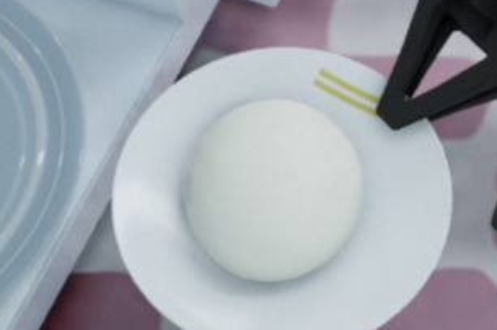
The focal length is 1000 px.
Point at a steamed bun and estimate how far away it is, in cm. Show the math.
Position in the image: (264, 163)
Edges: (210, 253), (337, 126)
Apparent size = √((337 − 210)² + (253 − 126)²) = 180 px
Physical size ≈ 8.3 cm
Depth = focal length × physical size ÷ apparent size = 1000 × 8.3 ÷ 180 = 46.1 cm
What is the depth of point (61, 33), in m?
0.556
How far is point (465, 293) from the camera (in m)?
0.532
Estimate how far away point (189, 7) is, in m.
0.561
